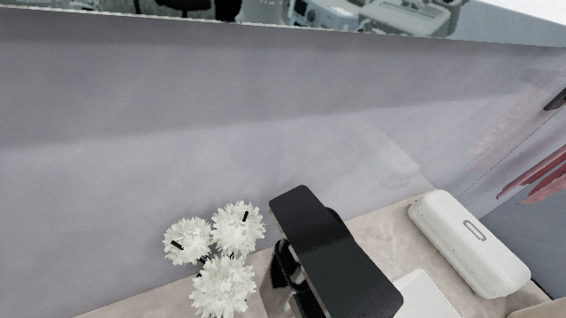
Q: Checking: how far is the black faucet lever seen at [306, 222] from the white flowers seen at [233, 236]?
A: approximately 6 centimeters
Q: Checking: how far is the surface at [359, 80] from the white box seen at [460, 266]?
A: approximately 34 centimeters
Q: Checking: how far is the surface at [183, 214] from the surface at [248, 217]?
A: approximately 5 centimeters
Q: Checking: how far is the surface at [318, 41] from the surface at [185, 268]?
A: approximately 27 centimeters
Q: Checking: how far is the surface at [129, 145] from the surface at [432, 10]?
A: approximately 18 centimeters
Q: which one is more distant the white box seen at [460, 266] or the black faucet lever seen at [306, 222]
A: the white box
